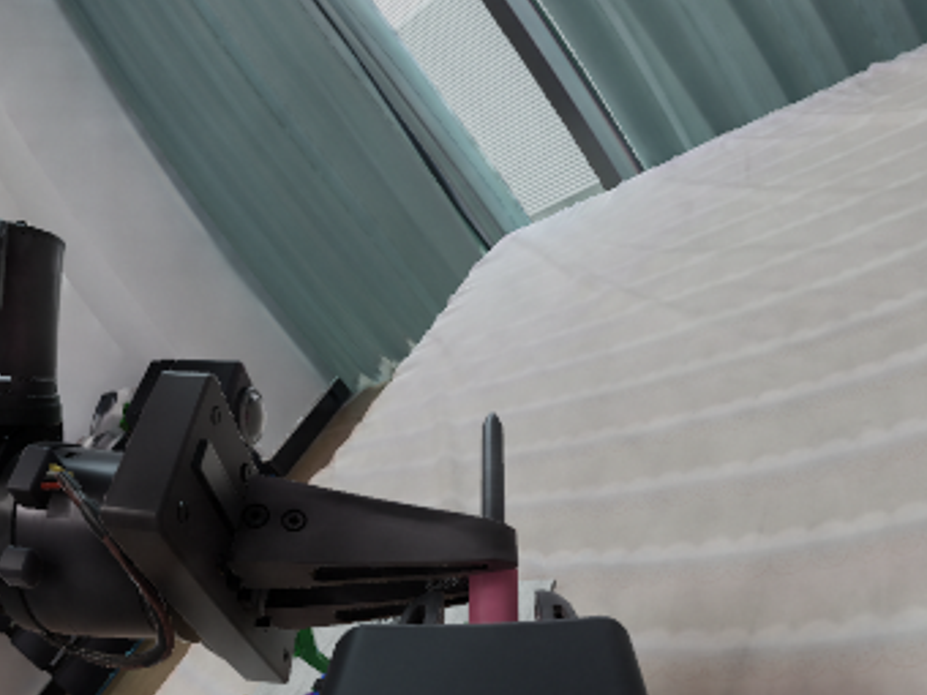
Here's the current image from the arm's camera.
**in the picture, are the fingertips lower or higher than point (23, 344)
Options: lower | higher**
lower

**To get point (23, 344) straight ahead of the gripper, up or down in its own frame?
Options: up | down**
up

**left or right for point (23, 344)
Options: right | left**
left

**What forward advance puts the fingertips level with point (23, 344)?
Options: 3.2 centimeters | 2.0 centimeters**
2.0 centimeters

